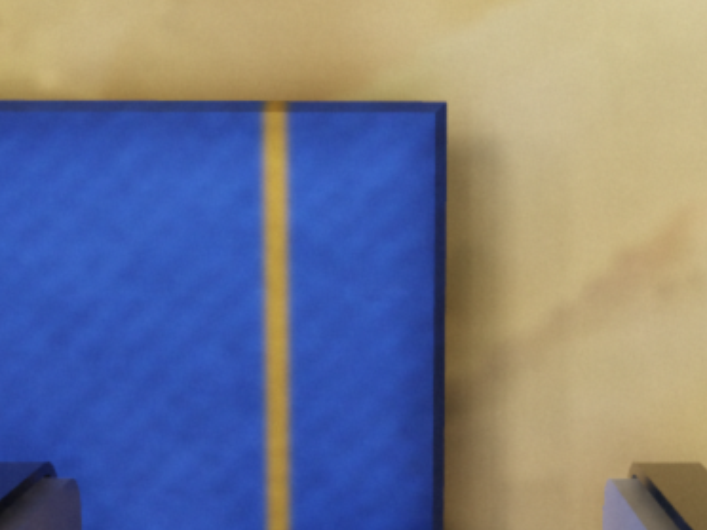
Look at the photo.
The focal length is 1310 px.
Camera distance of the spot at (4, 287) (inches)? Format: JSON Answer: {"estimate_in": 5.0}
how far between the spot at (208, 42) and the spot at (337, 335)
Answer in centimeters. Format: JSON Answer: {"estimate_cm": 3.3}
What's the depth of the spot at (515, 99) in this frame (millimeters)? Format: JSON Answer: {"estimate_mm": 133}
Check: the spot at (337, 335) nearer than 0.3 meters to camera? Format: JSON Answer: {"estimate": true}
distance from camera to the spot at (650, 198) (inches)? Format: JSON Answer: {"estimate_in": 5.3}
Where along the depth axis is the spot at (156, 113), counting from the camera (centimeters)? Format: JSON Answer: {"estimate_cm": 12.5}
